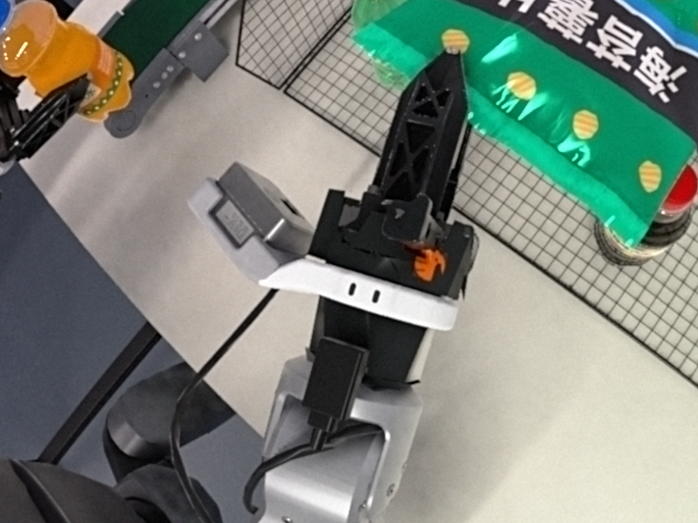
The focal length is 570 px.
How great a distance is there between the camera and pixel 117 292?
1.45m

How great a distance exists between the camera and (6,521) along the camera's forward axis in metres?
0.30

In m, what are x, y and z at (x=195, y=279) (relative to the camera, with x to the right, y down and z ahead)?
(-0.145, 0.016, 0.524)

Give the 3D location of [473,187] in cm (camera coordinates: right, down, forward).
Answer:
(10.6, -6.3, 47.2)

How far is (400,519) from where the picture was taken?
0.44m

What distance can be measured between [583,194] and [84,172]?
54.2cm

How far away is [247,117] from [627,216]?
1.332 feet

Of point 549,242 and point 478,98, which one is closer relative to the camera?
point 478,98

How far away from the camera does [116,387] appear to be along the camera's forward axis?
129.6 cm

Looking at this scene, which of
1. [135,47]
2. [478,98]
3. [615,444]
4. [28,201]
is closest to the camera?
[478,98]

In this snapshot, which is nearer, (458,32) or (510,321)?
(458,32)

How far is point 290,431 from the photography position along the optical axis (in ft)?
0.70

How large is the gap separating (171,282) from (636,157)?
1.421 ft

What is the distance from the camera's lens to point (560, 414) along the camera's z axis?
16.59 inches

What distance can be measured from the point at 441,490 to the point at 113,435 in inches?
16.08

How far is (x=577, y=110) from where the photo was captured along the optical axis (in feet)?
0.73

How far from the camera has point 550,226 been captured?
1.475ft
